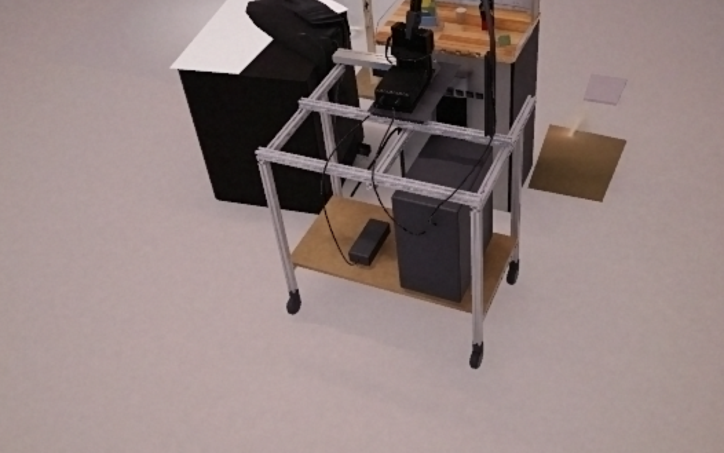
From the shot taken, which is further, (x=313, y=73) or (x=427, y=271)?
(x=313, y=73)

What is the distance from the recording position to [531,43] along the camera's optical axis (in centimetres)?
222.6

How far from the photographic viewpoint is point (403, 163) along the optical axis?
250.1 centimetres

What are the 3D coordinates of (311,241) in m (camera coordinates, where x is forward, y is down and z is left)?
(2.193, 0.040, 0.134)

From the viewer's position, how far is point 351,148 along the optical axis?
266.1 centimetres

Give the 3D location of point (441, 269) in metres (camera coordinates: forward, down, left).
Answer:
(1.922, 0.100, -0.186)

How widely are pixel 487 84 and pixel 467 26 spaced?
530mm

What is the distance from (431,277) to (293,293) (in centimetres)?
42.7

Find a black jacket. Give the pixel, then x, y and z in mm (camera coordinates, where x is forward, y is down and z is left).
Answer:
(324, 29), at (2323, -561, 108)

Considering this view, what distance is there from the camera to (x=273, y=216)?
6.618 feet

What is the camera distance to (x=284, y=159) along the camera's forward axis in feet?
6.087

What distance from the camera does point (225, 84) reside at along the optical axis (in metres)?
2.285

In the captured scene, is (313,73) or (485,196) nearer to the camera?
(485,196)

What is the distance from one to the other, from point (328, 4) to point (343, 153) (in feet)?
1.504

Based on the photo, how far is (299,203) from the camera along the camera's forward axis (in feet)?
8.269

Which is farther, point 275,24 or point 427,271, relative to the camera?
point 275,24

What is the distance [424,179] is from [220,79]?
740 mm

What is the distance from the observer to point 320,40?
2.281 meters
